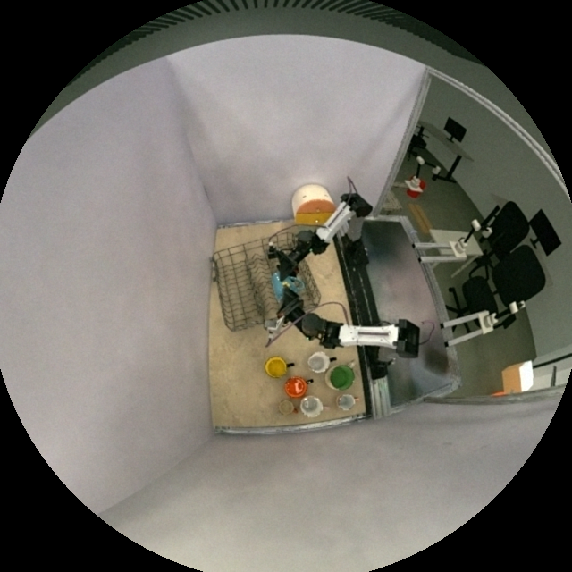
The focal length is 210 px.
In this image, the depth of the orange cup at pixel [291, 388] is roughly 81.6cm.
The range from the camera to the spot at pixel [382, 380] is 82.0cm.
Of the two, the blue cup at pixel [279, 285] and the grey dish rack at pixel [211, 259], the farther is the grey dish rack.
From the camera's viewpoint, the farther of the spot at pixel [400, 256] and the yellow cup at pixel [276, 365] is the spot at pixel [400, 256].
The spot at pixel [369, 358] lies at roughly 85.9cm from the camera.
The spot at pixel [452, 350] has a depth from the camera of 85.7cm.
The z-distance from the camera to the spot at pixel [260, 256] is 111.6cm.
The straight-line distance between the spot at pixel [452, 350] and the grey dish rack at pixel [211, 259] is 143.5cm.
